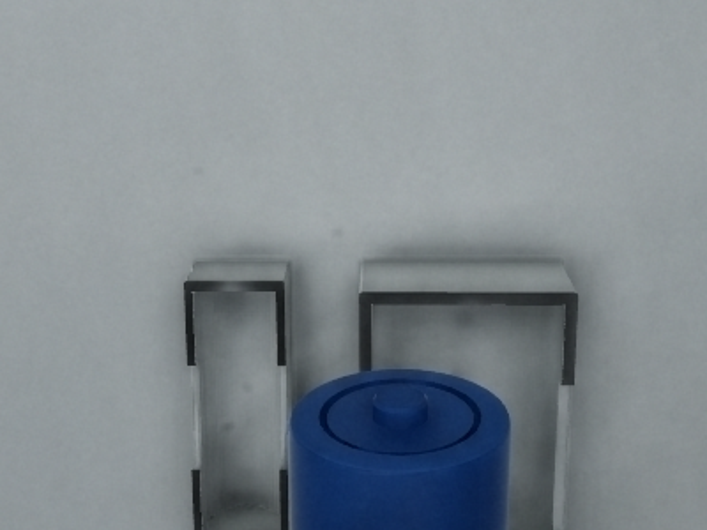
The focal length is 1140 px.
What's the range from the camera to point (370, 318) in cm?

20.4 centimeters

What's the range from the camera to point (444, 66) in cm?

21.0 centimeters

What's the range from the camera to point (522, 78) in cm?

21.0 centimeters

